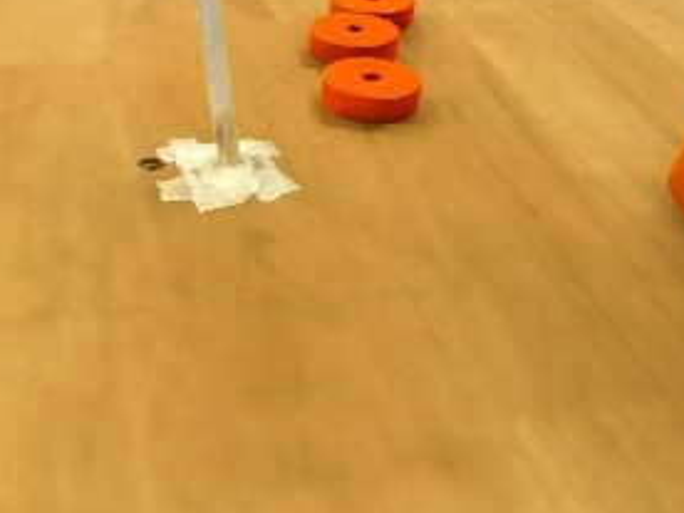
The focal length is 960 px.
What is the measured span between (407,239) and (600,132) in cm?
10.8

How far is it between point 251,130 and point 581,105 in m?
0.126

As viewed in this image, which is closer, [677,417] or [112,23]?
[677,417]

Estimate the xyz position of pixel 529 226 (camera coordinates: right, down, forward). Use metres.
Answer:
(0.055, -0.009, 0.303)

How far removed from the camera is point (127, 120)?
0.340 metres

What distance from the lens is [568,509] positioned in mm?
208

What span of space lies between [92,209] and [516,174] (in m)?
0.139

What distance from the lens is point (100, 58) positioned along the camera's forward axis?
1.257 ft

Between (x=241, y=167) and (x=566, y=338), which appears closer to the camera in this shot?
(x=566, y=338)

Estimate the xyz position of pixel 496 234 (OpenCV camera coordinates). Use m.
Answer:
(0.045, -0.006, 0.298)

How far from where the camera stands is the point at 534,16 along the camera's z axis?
457mm

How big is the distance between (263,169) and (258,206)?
0.021 meters

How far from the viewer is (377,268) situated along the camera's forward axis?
27.6 centimetres

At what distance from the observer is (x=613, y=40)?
17.25 inches

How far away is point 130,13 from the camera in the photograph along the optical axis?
426 mm

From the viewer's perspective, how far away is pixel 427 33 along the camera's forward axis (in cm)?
43.1

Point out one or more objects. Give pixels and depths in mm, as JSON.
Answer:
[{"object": "orange disc", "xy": [380, 6], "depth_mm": 423}, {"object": "taped stick", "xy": [216, 169], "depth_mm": 310}]
